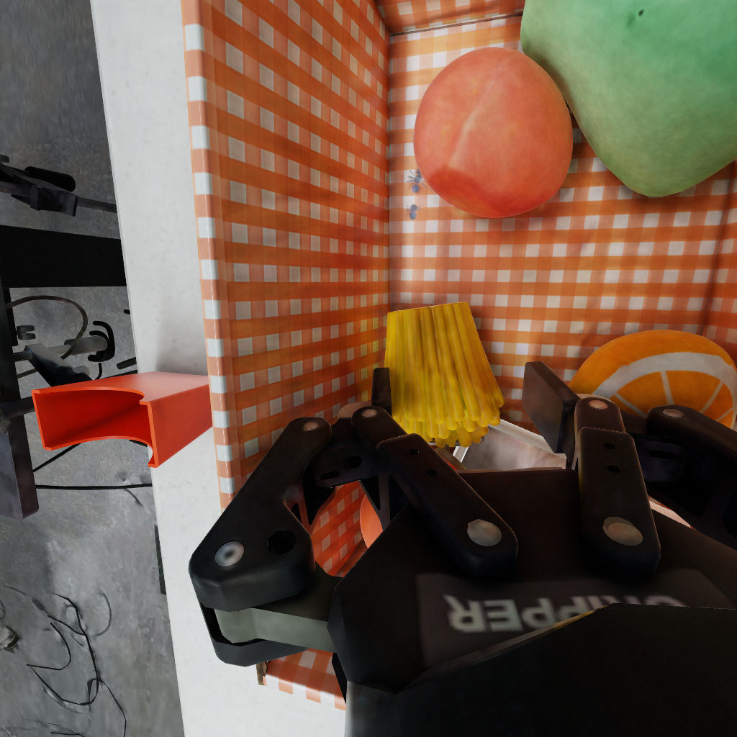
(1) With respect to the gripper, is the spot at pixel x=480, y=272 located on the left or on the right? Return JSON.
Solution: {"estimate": "right"}
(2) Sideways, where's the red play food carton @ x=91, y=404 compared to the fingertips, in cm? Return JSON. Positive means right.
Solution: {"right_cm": -19.1}
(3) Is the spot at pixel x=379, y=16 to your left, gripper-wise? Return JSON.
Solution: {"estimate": true}
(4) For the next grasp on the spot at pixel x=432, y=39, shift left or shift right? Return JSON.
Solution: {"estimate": "left"}
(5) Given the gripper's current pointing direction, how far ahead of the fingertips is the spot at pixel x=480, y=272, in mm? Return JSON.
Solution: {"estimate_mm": 19}
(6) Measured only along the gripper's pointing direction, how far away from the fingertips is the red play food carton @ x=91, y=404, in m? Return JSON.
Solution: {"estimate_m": 0.024}
